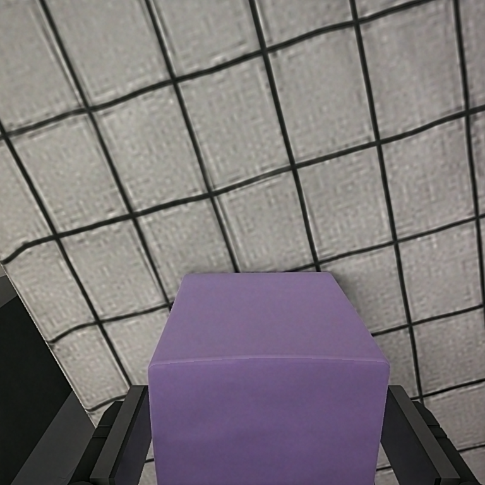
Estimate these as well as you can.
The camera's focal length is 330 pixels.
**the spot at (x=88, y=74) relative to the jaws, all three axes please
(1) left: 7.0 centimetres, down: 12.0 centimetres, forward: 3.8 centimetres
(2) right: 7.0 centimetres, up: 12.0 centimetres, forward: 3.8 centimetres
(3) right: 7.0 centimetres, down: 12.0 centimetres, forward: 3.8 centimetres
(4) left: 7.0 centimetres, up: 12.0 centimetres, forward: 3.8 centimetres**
(4)

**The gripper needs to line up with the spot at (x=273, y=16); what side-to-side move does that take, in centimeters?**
Right: 0.3 centimetres

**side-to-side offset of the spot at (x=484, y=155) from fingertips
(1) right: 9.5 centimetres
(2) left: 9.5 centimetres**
(1)

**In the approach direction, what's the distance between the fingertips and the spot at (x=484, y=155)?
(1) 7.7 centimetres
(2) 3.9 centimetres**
(2)

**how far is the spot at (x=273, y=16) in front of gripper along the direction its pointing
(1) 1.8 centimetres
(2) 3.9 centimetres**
(2)

